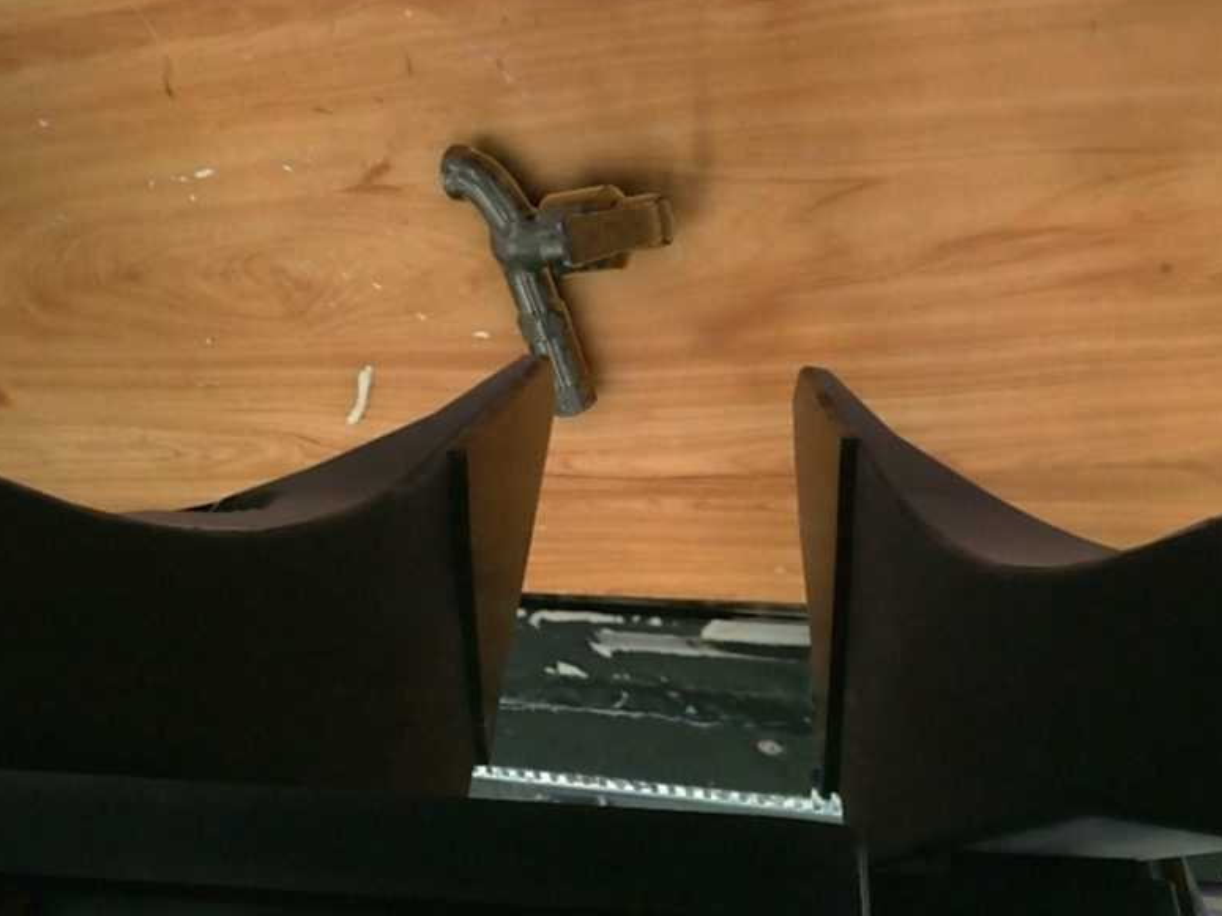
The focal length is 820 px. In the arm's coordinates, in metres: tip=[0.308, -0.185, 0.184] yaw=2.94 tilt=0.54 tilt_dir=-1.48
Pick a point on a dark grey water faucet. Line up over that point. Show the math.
Dark grey water faucet: at (598, 238)
Where the gripper would land: (778, 157)
Offset right in the picture: about -0.045 m
Offset up in the picture: about -0.013 m
Picture right, in the arm's axes = (cos(yaw), sin(yaw)) = (cos(2.94), sin(2.94)) = (-0.980, 0.200)
Picture up, in the arm's axes = (-sin(yaw), cos(yaw)) = (-0.200, -0.980)
Move = offset right * picture right + offset up * picture up = -0.045 * (-0.980, 0.200) + (-0.013) * (-0.200, -0.980) = (0.047, 0.004) m
Goal = tip + move = (0.308, -0.185) + (0.047, 0.004) = (0.355, -0.181) m
Length of the move = sqrt(0.047^2 + 0.004^2) = 0.047 m
Lined up before the move (within 0.02 m)? 0.047 >= 0.02, so no
